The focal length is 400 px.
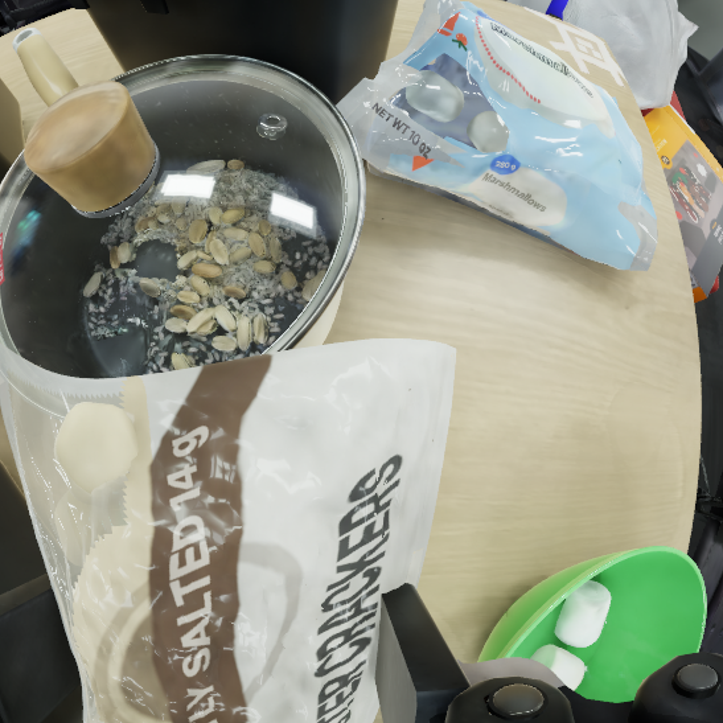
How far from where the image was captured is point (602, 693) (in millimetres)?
163

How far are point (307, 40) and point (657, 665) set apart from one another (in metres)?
0.39

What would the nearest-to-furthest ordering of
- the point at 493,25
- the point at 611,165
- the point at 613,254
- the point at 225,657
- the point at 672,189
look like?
the point at 225,657, the point at 493,25, the point at 611,165, the point at 613,254, the point at 672,189

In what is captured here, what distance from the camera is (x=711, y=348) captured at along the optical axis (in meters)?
1.11

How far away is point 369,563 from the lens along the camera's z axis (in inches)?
2.34

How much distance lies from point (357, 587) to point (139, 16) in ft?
0.83

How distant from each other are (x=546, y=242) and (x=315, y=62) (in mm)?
174

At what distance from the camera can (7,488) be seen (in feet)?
0.50

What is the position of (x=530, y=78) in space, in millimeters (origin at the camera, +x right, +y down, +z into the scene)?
(96, -153, 168)

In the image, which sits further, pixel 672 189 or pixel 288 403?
pixel 672 189

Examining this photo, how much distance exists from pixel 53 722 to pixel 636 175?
0.39m

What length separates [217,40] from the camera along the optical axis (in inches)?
5.37

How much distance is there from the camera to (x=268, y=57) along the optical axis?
0.14m

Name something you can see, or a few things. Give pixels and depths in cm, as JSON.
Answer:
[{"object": "white saucepan", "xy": [57, 76], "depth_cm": 14.1}, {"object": "marshmallow", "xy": [587, 609], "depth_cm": 17.2}]

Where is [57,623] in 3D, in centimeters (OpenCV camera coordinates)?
(-5.0, 4.3, 4.2)

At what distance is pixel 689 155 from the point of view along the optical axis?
0.48 meters

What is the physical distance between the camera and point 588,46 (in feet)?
0.97

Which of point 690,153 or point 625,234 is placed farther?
point 690,153
